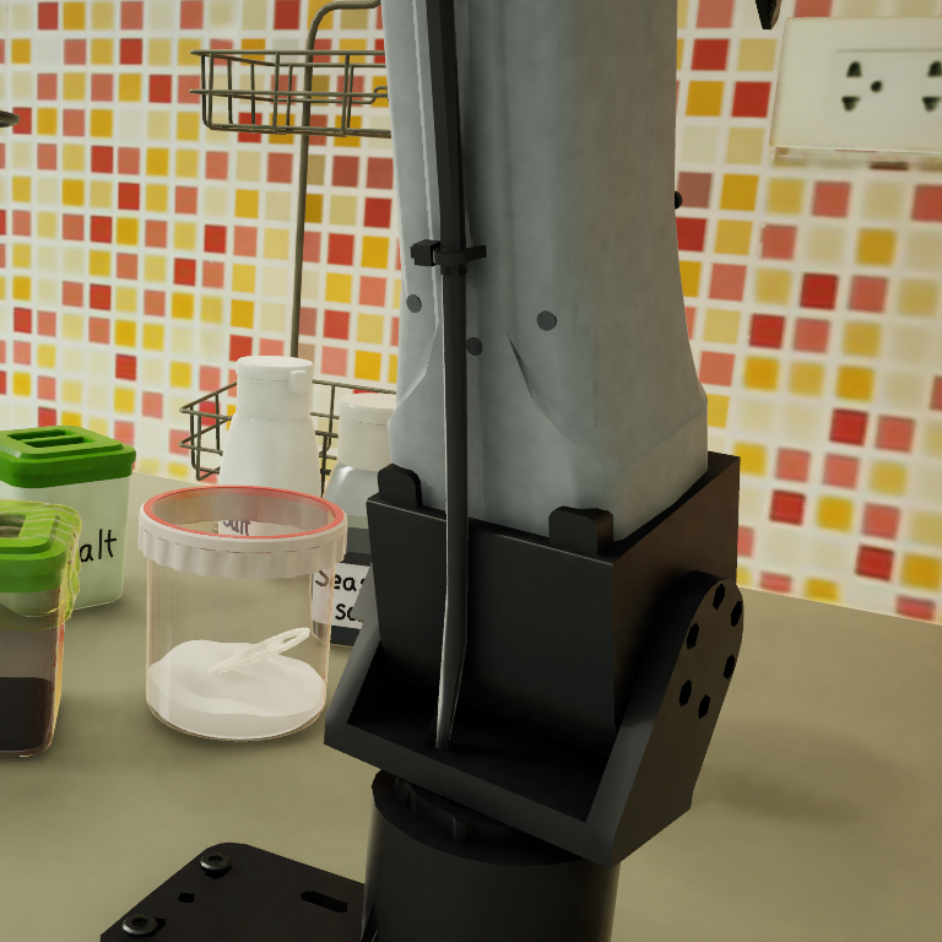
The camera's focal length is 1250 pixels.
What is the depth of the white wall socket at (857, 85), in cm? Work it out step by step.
Real span ≈ 6.8 cm
Endpoints: (857, 17), (857, 149)
Span in the image = 149 - 17 = 132 px
Distance = focal length * real span / span in the image = 1250 * 6.8 / 132 = 64.4 cm
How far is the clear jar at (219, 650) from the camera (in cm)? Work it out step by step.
Real span ≈ 7.5 cm
Endpoints: (146, 648), (328, 654)
Span in the image = sqrt((328 - 146)^2 + (654 - 648)^2) = 182 px
Distance = focal length * real span / span in the image = 1250 * 7.5 / 182 = 51.5 cm
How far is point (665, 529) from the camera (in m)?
0.27
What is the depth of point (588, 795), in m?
0.28
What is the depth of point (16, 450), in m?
0.61
